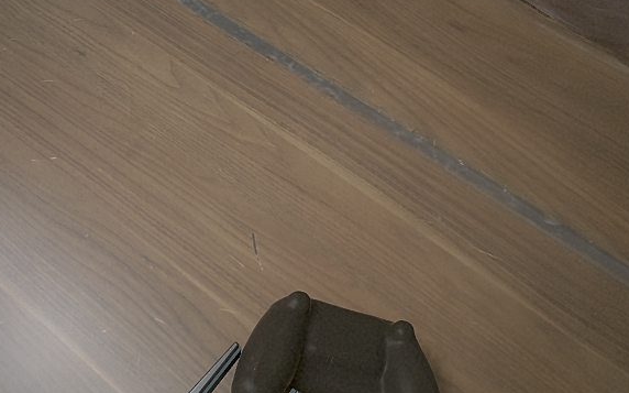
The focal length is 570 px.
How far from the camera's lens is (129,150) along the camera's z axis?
577mm

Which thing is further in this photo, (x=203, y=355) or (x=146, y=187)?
(x=146, y=187)

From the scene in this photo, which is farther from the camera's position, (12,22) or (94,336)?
(12,22)

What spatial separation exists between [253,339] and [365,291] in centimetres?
15.3

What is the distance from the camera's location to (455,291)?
53.4 centimetres

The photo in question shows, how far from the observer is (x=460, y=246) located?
55.5cm

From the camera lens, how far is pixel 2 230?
1.741 feet

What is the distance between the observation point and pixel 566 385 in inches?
19.75

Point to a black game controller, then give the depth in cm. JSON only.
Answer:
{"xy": [275, 364], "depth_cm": 39.1}

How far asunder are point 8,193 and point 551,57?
613 millimetres

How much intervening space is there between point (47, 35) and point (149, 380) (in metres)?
0.40

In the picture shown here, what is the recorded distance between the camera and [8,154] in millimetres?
566

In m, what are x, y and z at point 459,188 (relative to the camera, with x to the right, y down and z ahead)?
(0.150, -0.008, 0.583)

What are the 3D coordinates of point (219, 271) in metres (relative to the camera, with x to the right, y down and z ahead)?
(-0.088, 0.069, 0.527)

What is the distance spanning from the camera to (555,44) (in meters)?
0.68

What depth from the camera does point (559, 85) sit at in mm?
654

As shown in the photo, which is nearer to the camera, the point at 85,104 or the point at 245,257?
the point at 245,257

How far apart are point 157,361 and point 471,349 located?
10.85 inches
